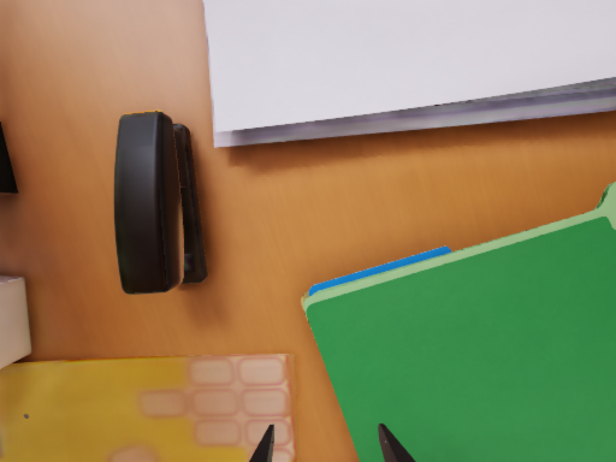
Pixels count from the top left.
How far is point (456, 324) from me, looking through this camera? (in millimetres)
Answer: 169 mm
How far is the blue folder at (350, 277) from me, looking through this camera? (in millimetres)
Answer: 166 mm
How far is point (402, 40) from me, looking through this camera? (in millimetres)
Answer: 162 mm
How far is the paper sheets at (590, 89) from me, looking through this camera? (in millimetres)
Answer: 163 mm
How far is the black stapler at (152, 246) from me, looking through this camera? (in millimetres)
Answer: 147 mm
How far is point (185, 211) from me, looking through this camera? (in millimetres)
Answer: 188 mm
